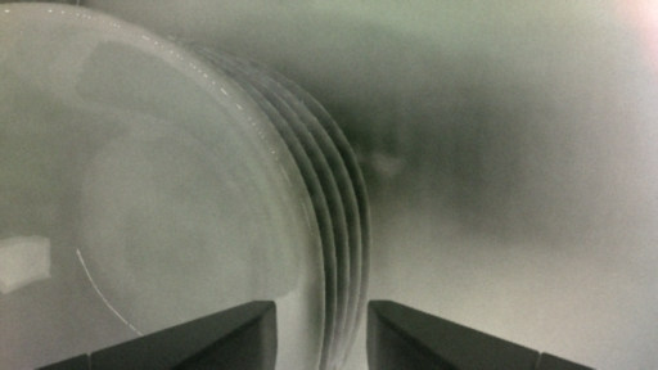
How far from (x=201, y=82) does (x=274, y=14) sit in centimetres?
7.0

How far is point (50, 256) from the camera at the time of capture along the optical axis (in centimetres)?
13.6

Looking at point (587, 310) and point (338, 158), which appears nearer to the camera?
point (338, 158)

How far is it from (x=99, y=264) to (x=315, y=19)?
109mm

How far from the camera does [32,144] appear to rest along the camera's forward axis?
0.121 m

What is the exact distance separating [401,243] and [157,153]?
8.1 centimetres

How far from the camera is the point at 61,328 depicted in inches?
5.29

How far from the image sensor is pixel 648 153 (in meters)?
0.103

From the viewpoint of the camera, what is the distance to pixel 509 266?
12.2cm

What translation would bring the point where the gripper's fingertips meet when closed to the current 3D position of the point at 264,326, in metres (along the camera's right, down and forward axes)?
(-0.008, -0.004, -0.015)

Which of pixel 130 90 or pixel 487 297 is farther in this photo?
pixel 487 297

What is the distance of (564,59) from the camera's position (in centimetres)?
10.6

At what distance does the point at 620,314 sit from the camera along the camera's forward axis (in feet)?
0.373

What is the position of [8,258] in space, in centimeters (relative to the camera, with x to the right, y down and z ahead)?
(-10.4, 2.4, 13.0)

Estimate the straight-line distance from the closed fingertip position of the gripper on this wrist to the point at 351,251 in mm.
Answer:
26

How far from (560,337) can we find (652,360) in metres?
0.023

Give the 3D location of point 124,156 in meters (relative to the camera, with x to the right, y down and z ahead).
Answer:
(-0.062, -0.009, 0.121)

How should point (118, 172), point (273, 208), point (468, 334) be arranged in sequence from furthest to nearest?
point (118, 172) > point (273, 208) > point (468, 334)

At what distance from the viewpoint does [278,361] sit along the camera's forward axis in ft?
0.314

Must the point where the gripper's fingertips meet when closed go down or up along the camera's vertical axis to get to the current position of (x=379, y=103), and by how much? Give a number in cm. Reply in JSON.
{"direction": "up", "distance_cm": 5.0}

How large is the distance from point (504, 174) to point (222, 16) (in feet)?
0.351

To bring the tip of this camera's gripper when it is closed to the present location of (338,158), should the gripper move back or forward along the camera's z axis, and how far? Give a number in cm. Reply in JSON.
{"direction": "forward", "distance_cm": 1.9}

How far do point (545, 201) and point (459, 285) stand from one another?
37 mm

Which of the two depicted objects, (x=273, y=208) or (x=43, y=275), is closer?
(x=273, y=208)

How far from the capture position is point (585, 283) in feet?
0.378

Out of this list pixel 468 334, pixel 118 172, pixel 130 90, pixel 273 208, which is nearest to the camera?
pixel 468 334

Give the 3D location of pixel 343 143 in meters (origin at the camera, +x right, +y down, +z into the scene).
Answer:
(0.004, -0.010, 0.098)
